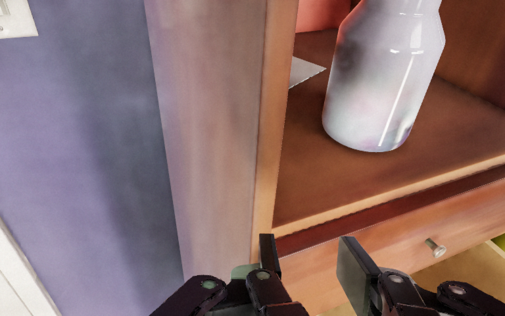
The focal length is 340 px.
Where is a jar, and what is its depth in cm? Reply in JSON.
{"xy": [398, 51], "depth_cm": 25.9}
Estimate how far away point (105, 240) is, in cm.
73.2
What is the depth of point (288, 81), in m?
0.171
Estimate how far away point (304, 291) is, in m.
0.288
